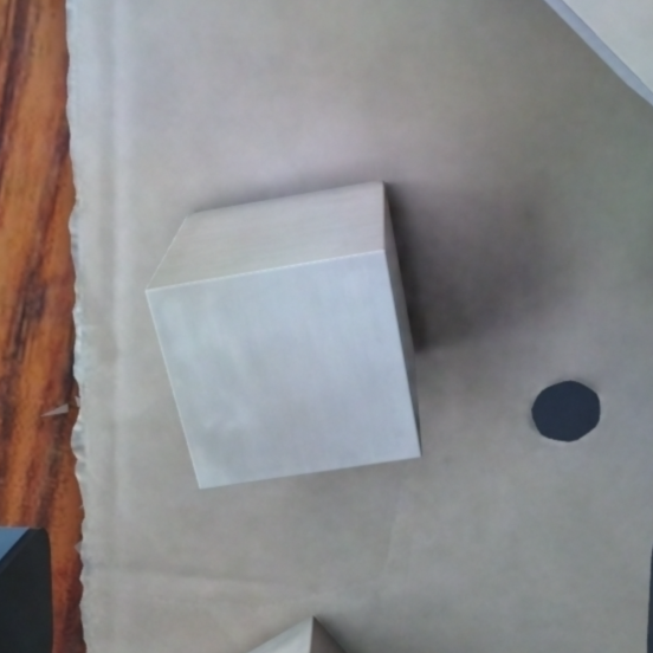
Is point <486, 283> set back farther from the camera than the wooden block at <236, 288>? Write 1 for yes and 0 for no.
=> 1
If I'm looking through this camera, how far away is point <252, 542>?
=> 348 mm
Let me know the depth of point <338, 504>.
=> 341 mm
